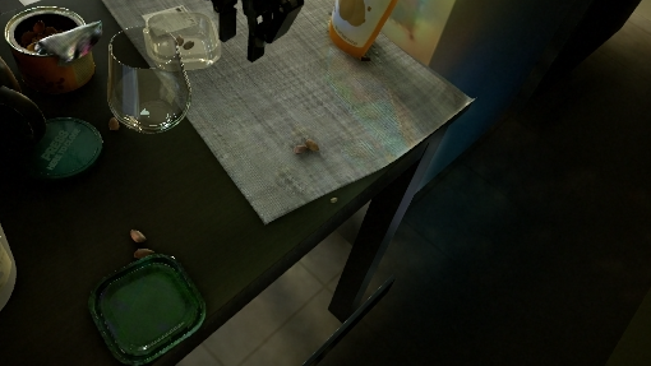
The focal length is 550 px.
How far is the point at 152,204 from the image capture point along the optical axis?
0.585 meters

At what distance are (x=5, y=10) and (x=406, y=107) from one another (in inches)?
50.49

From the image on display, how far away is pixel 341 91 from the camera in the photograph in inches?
28.86

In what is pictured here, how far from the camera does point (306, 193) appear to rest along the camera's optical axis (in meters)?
0.625

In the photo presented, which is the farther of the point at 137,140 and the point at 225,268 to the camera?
the point at 137,140

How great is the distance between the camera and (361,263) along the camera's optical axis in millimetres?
1106

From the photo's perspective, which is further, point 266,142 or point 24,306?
point 266,142

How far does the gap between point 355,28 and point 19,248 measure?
0.484m

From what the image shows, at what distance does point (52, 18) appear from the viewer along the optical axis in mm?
661

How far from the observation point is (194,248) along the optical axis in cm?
56.3

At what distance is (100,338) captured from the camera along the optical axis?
495mm

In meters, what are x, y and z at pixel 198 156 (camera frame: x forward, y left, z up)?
(0.633, 0.146, 0.031)

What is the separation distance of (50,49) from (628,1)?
6.054 feet

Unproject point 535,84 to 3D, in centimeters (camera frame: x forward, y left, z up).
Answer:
(173.5, -66.2, 31.0)

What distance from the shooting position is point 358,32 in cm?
74.9

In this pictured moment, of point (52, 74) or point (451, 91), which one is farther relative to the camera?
point (451, 91)
